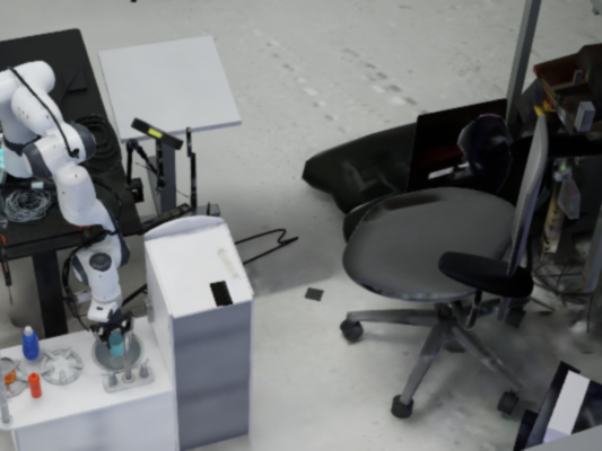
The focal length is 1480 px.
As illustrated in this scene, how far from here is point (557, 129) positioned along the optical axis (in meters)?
5.211

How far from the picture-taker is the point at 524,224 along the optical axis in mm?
4340

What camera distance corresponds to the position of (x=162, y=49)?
5294mm

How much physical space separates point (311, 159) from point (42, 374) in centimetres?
154.7

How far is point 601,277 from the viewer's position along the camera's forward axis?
18.065ft

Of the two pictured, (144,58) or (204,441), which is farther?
(144,58)

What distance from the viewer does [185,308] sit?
4294mm

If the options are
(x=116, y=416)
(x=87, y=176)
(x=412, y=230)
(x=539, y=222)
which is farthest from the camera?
(x=539, y=222)

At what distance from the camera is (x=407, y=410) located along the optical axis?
502.2cm

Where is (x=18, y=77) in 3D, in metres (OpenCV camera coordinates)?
(-0.840, -0.442, 4.399)

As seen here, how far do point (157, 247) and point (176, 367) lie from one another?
0.375m

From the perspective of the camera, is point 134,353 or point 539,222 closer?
point 134,353

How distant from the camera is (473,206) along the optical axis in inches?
199.16

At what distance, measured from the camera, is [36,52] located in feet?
16.997

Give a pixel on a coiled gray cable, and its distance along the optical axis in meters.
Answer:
(40, 208), 4.644 meters

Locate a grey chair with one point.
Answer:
(421, 251)

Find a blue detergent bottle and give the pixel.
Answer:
(29,346)

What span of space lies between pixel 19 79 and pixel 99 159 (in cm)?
52.0

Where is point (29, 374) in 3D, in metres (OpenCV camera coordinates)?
(-0.819, 0.452, 4.466)

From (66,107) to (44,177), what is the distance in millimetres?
781
